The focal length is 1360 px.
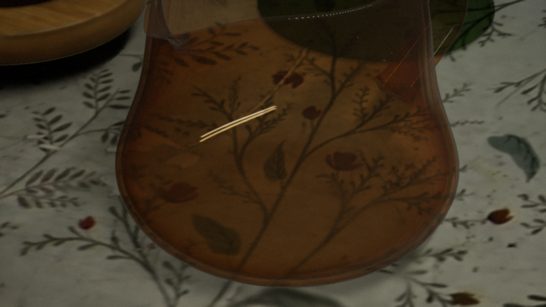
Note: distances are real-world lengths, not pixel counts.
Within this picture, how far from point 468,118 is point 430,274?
92 millimetres

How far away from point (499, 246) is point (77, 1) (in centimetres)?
17.9

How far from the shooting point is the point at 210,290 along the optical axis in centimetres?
40.1

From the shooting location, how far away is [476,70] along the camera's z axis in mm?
511

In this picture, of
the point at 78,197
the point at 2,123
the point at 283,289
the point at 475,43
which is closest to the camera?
the point at 283,289

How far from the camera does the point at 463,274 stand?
0.41 metres

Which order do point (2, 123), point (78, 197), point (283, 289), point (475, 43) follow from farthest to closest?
point (475, 43)
point (2, 123)
point (78, 197)
point (283, 289)

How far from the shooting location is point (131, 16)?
0.50 meters

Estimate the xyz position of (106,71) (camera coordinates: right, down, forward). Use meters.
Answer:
(-0.062, -0.031, 0.508)

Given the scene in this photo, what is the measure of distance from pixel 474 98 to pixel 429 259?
0.323 feet

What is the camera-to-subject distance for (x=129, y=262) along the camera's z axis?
0.41m

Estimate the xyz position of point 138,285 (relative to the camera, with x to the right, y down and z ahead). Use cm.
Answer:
(-4.0, 3.9, 40.3)

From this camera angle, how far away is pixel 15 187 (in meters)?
0.45

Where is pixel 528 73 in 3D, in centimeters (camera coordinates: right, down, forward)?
(9.6, -3.0, 51.0)

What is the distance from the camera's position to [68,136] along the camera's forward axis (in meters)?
0.47

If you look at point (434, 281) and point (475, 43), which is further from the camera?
point (475, 43)

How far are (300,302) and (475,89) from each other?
0.458ft

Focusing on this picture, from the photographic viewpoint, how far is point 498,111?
0.49m

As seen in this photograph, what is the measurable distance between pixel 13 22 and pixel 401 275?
0.17 meters

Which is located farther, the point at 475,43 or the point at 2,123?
the point at 475,43

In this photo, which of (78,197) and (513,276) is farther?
(78,197)

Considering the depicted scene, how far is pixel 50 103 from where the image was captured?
1.604 ft

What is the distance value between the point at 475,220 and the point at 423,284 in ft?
0.12
